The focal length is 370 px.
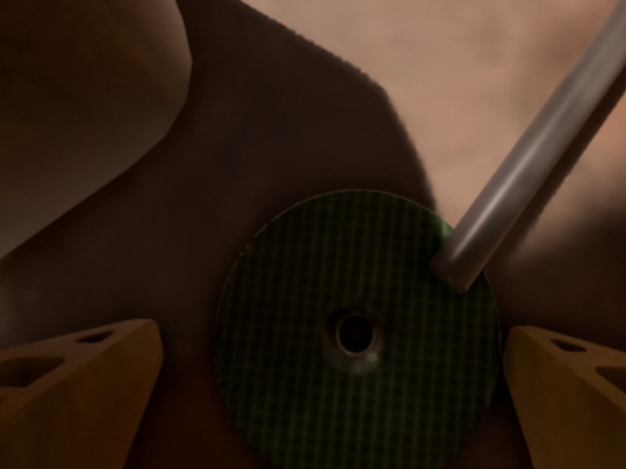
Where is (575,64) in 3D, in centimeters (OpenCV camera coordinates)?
(7.0, -4.5, 8.8)

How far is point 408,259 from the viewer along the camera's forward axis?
95 millimetres

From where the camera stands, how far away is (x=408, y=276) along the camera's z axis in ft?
0.31

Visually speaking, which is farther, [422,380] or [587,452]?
[422,380]

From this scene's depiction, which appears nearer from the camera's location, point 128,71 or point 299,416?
point 128,71

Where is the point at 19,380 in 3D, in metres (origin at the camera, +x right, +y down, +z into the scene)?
(-0.054, 0.027, 0.078)

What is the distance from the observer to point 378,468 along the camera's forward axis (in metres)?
0.09

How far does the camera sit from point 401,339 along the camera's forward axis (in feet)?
0.31

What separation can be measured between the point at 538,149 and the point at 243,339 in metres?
0.09

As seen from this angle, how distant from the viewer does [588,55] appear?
8.6 centimetres

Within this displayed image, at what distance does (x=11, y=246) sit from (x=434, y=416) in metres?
0.11

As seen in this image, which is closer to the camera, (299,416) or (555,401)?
(555,401)

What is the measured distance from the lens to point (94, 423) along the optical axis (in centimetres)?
7.8

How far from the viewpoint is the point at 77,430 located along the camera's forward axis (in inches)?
2.90

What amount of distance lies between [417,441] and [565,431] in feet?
0.11

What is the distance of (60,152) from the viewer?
75mm

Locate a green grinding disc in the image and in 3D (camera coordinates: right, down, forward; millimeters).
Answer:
(332, 408), at (6, 42, 96)
